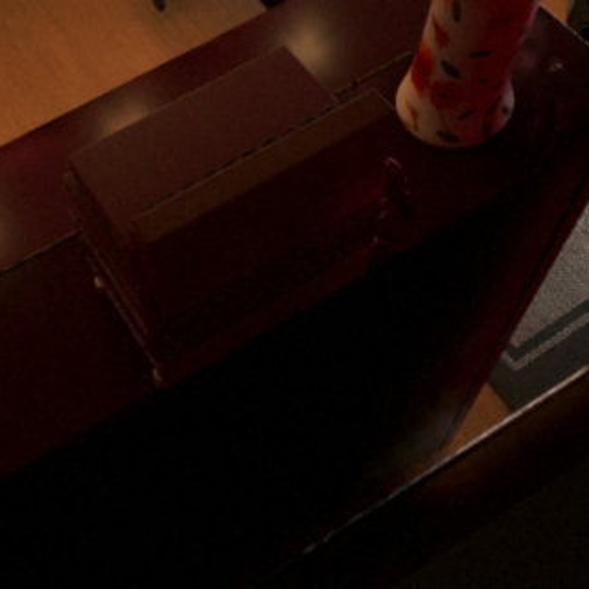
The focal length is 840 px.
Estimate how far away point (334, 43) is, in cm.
107.6
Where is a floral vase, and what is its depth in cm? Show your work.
Location: (448, 63)
Edges: (416, 54), (509, 78)
Apparent size = sqrt((509 - 416)^2 + (78 - 54)^2) = 96 px
Physical size: about 10.5 cm
Depth = focal length * physical size / apparent size = 840 * 10.5 / 96 = 91.9 cm
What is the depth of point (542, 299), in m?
2.270
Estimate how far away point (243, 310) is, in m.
0.808
